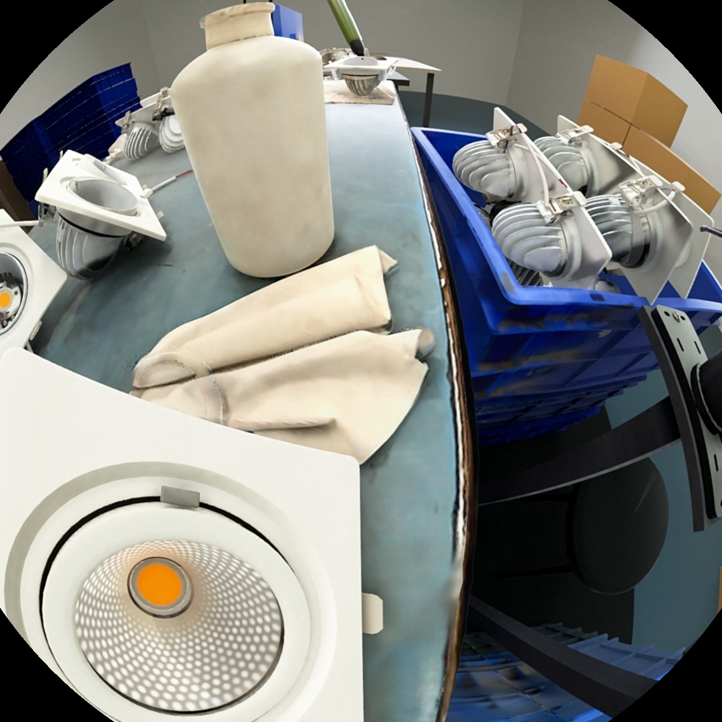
Is the white light fixture near (88, 194) at a shallower depth than the crate near (529, 409)?
[A] No
[B] Yes
-> [B]
Report the depth value at the cream plastic bottle near (275, 183).
[A] 0.62 metres
[B] 0.31 metres
[C] 0.15 metres
-> [C]
Check the photo: how much farther is the surface at (511, 379) than the surface at (305, 180)?
[A] 0.18 metres
[B] 0.27 metres
-> [B]
Find the real distance, not the image one, between the crate near (529, 409) and the cream plastic bottle near (275, 183).
[A] 0.65 metres
[B] 1.10 metres
-> [A]
need distance the white light fixture near (88, 194) to the surface at (355, 298)
[A] 0.16 metres
[B] 0.34 metres
-> [B]
Can you tell how far the surface at (355, 298) is from the camera?
[A] 0.20 metres
[B] 0.39 metres
-> [A]
Tell me how far into the scene the surface at (300, 244) sits, measured from the camera.
[A] 0.95 metres
[B] 0.09 metres
[C] 0.20 metres
[D] 0.44 metres
-> [C]
Could you work out the distance between the surface at (315, 447) and the surface at (305, 180)?
[A] 0.30 metres
[B] 0.56 metres
[C] 0.16 metres
[D] 1.06 metres
-> [C]
